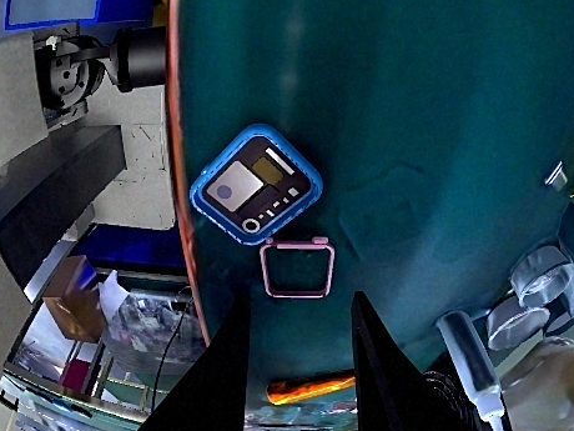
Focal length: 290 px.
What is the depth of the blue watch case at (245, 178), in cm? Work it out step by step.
True size ≈ 3.9 cm
Edge pixels: (220, 153), (289, 222)
Size in pixels = √((289 - 220)² + (222 - 153)²) = 98 px
Depth = focal length × true size / size in pixels = 290 × 3.9 / 98 = 11.5 cm
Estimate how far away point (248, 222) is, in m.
0.12
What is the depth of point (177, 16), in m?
0.07
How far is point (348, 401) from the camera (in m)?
0.28
